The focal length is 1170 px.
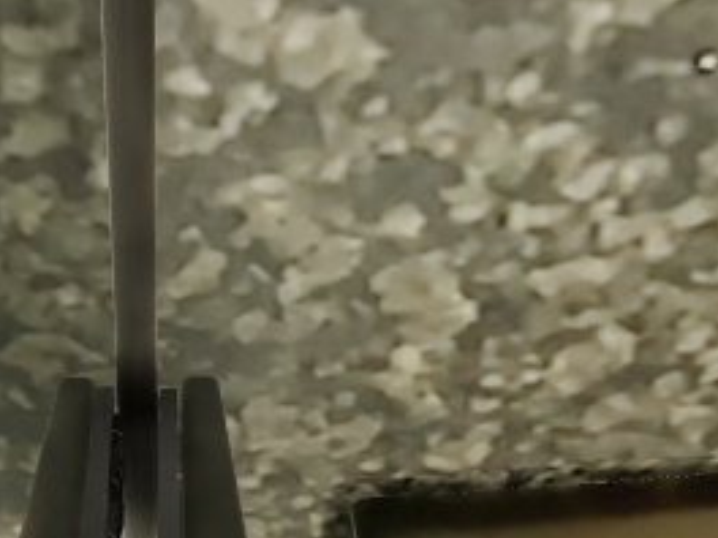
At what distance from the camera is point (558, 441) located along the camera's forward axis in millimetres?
328

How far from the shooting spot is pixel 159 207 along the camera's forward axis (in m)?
0.248

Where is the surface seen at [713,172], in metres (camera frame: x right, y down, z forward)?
(0.073, -0.021, 0.259)

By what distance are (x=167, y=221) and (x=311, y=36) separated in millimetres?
56

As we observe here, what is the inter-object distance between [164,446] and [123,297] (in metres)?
0.018

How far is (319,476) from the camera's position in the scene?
13.03 inches

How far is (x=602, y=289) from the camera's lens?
28.3 cm

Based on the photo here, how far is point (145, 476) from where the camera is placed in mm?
129

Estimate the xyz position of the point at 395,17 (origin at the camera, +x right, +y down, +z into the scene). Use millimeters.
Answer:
(6, -47, 219)

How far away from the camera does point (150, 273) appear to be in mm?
108

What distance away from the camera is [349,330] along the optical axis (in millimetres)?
285

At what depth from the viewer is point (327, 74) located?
0.227 m

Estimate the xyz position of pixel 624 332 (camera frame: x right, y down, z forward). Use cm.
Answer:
(6.2, 1.5, 29.6)

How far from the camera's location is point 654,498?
341 mm
